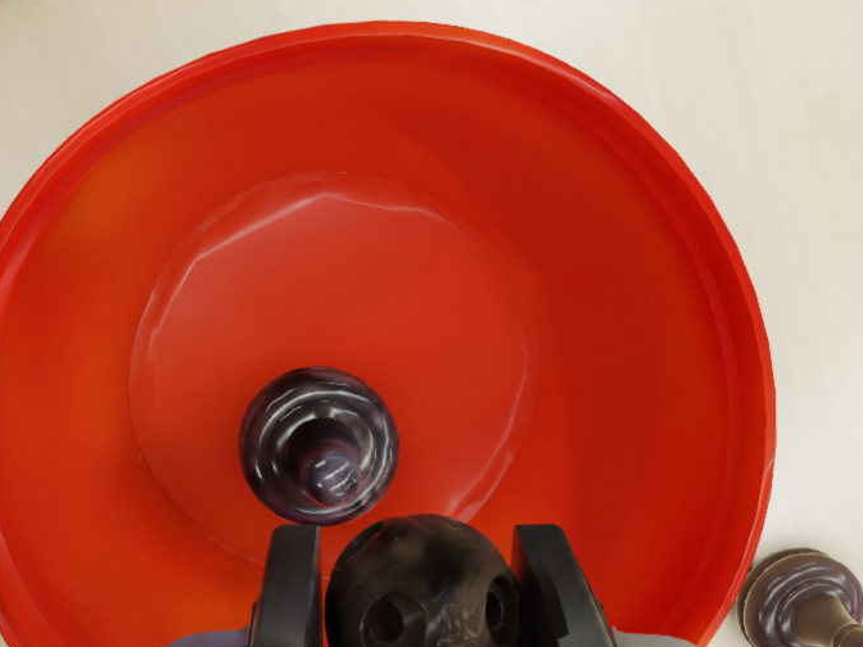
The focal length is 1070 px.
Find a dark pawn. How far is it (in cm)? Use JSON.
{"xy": [326, 478], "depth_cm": 21.4}
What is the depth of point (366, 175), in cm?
24.4
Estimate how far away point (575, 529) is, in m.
0.24
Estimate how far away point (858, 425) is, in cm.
27.2
